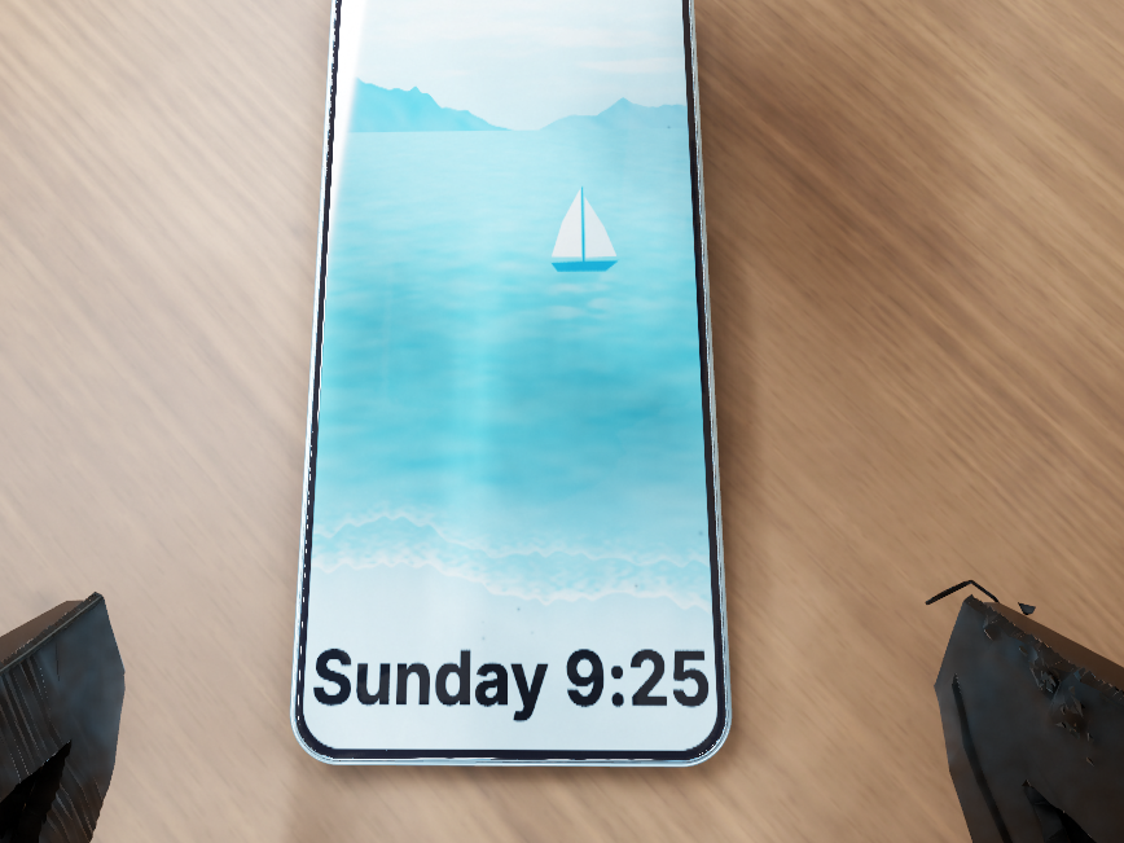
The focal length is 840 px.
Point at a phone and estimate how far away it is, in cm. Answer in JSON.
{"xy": [496, 123], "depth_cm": 15.7}
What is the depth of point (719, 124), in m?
0.17
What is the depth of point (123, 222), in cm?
16.1
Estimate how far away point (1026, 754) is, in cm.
8.5
